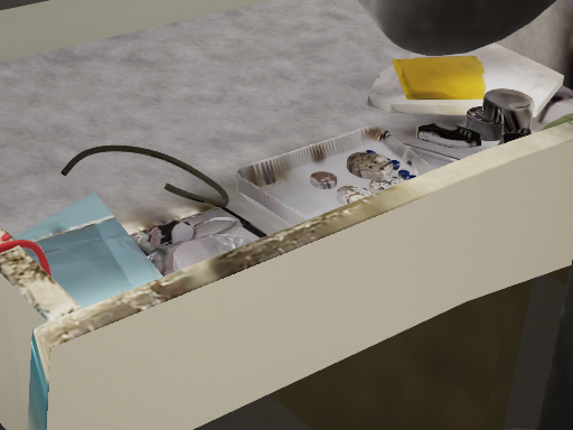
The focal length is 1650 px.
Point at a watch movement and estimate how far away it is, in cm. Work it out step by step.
Pixel: (365, 160)
Opposite edges: (346, 164), (400, 164)
Size in pixels = 400 − 346 = 54 px
Actual size ≈ 4.0 cm
Distance = focal length × actual size / size in pixels = 1650 × 4.0 / 54 = 122.2 cm
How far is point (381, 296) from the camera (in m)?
1.016
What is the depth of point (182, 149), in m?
1.199
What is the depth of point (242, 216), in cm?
112.3
